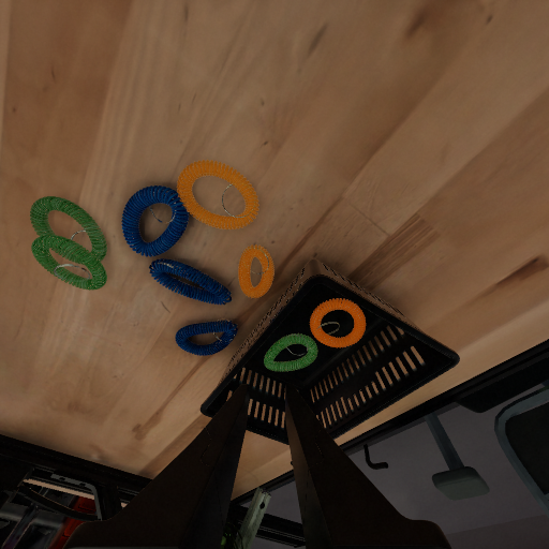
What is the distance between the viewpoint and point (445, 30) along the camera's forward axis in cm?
11.0

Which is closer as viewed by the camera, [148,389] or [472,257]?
[472,257]

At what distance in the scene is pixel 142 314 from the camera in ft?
0.69

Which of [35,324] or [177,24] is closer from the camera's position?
[177,24]

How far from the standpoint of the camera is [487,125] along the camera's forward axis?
5.05 inches

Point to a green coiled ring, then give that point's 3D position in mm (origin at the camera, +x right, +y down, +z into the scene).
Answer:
[87,256], at (-130, -12, 162)

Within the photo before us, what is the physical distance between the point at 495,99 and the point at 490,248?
9.2 centimetres

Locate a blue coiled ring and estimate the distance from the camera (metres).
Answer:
[160,193], 0.145 metres

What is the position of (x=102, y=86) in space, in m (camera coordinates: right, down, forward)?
(-0.093, -0.102, 0.127)

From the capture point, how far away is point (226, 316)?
20.8 centimetres

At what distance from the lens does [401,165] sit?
0.14 metres

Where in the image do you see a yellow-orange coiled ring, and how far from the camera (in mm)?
(184, 192), 145 mm

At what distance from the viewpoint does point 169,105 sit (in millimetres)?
130

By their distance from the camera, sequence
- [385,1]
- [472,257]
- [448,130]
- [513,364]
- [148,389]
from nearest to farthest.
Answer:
1. [385,1]
2. [448,130]
3. [472,257]
4. [513,364]
5. [148,389]

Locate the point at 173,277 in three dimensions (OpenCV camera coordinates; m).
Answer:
(-0.080, 0.002, 0.185)

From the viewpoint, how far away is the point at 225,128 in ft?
0.44

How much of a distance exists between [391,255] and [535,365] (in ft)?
2.99

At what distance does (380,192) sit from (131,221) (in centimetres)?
16.4

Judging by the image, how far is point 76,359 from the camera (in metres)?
0.25

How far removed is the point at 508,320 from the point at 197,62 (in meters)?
0.29

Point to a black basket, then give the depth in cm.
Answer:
(276, 324), 13.4 cm
